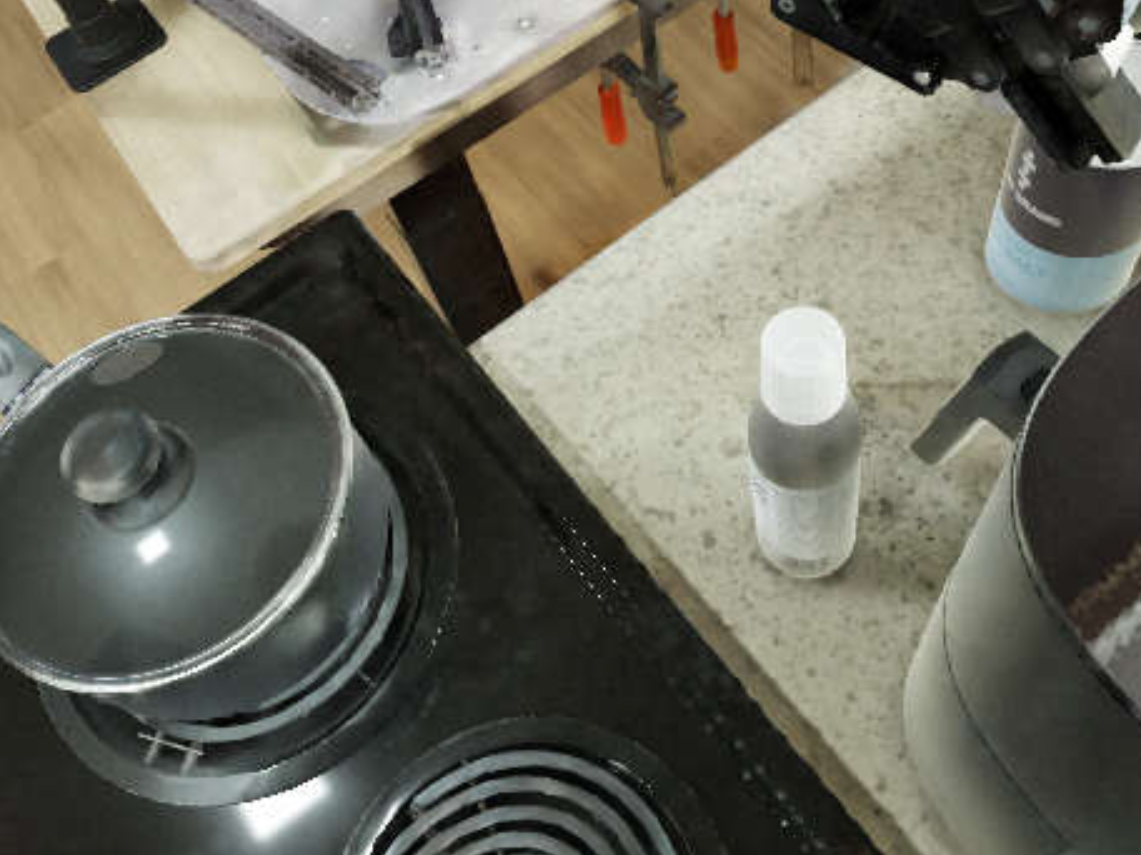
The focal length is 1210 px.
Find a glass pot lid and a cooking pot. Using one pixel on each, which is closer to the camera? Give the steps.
Glass pot lid: pixel (113, 506), depth ≈ 53.4 cm
Cooking pot: pixel (11, 378), depth ≈ 61.1 cm
Compare the depths: 53.4 < 61.1
Closer to the camera: glass pot lid
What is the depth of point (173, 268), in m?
1.952
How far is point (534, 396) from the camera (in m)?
0.733
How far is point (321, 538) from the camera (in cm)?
53.6
